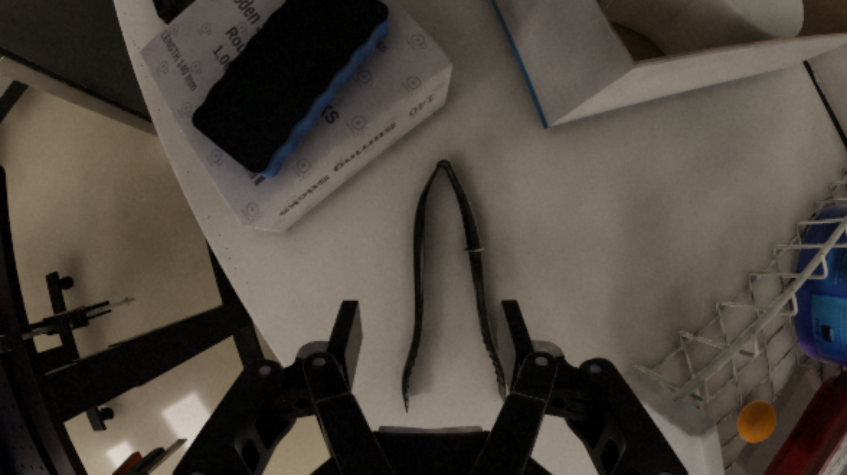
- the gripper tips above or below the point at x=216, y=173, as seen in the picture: below
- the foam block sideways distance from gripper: left: 7.1 cm
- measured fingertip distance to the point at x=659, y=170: 21.8 cm
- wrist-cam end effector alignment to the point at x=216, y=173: left: 11.4 cm, up: 5.5 cm
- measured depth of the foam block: 17.4 cm
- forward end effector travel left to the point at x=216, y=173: 4.1 cm
